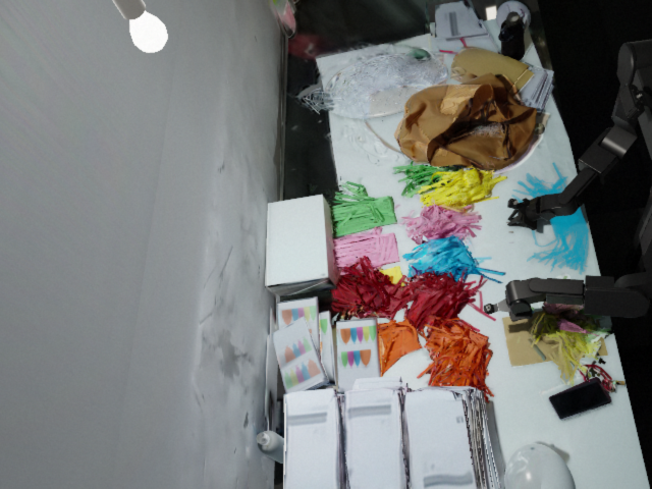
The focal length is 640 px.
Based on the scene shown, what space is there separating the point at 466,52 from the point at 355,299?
1.19 metres

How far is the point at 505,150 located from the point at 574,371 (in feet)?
2.90

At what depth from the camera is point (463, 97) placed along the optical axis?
2365 millimetres

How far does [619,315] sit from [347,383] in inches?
34.45

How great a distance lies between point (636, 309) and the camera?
1.75m

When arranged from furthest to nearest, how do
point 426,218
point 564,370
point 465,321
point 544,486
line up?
point 426,218, point 465,321, point 564,370, point 544,486

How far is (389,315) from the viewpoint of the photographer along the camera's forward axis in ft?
7.38

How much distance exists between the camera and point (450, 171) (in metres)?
2.48

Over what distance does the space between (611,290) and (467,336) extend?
0.52 m

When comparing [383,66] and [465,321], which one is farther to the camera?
[383,66]

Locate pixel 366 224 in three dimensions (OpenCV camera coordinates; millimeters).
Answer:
(154, -76, 2449)

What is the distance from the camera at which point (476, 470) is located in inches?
72.79

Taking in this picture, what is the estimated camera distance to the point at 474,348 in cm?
210.1

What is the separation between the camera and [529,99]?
2.50m

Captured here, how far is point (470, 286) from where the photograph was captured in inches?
88.27

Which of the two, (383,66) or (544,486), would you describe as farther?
(383,66)

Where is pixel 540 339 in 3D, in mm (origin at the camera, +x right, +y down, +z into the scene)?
(702, 312, 2095)

